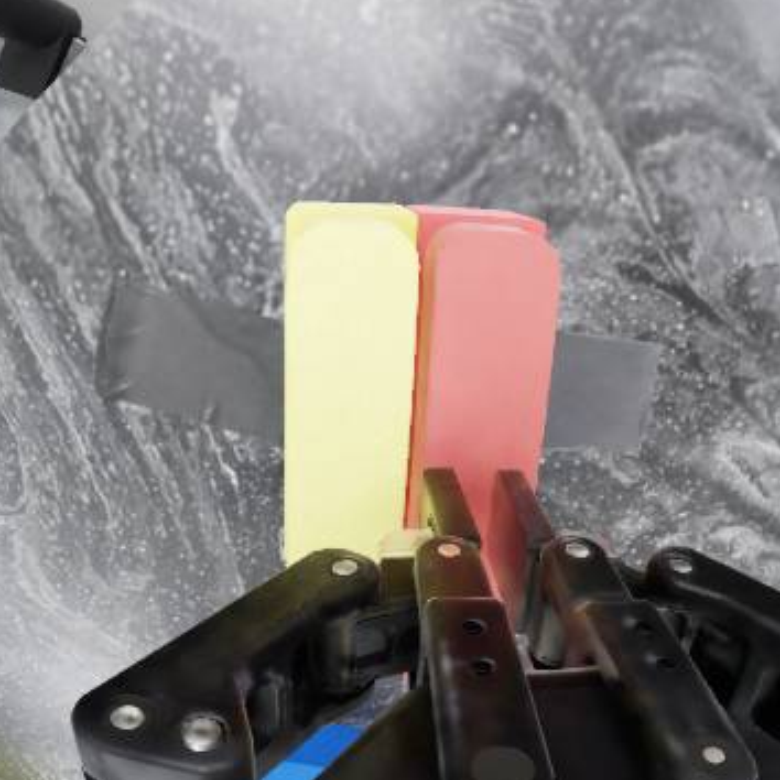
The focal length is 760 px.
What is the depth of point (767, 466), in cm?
29.5
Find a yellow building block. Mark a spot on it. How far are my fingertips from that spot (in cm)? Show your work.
Where the fingertips would meet: at (469, 507), depth ~ 17.4 cm
Yellow building block: at (351, 353), depth ~ 16.6 cm
Forward = object depth - fingertip depth = 16.6 - 17.4 = -0.8 cm
Right of the fingertips ~ -2.8 cm
Down from the fingertips ~ -3.4 cm
Total distance = sqrt(forward**2 + right**2 + down**2) = sqrt((-0.8)**2 + (-2.8)**2 + (-3.4)**2) = 4.5 cm
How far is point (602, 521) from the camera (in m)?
0.309
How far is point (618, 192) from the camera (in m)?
0.254
